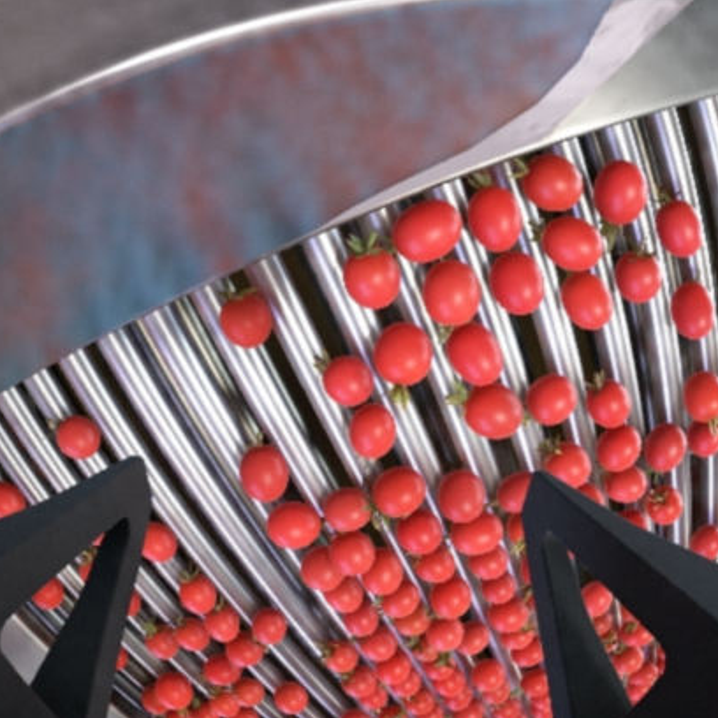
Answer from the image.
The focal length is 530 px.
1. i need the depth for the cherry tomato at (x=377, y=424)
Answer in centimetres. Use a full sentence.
The distance from the camera to the cherry tomato at (x=377, y=424) is 25.5 centimeters.
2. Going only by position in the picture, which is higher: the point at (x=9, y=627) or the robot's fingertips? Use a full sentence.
In the picture, the robot's fingertips appear higher than the point at (x=9, y=627).
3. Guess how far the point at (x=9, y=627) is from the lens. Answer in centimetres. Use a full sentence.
The range from the camera to the point at (x=9, y=627) is 29.5 centimeters.
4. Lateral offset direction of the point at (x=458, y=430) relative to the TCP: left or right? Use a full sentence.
In the photo, the point at (x=458, y=430) is found to the right of the gripper.
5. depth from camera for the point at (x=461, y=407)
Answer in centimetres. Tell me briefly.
The depth at the point at (x=461, y=407) is 27.3 centimeters.
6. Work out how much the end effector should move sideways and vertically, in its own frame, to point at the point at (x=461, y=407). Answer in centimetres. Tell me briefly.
Shift 6.1 centimeters right and 6.9 centimeters down.
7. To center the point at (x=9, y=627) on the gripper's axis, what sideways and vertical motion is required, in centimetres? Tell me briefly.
Shift 25.1 centimeters left and 23.2 centimeters down.
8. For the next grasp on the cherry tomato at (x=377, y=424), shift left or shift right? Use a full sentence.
The cherry tomato at (x=377, y=424) is positioned to the gripper's right.
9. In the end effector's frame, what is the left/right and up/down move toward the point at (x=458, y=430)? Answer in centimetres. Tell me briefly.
Move the gripper 6.0 centimeters right and 8.4 centimeters down.
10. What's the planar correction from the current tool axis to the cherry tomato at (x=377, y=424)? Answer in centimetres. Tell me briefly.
You'd move 1.5 centimeters right and 6.7 centimeters down.
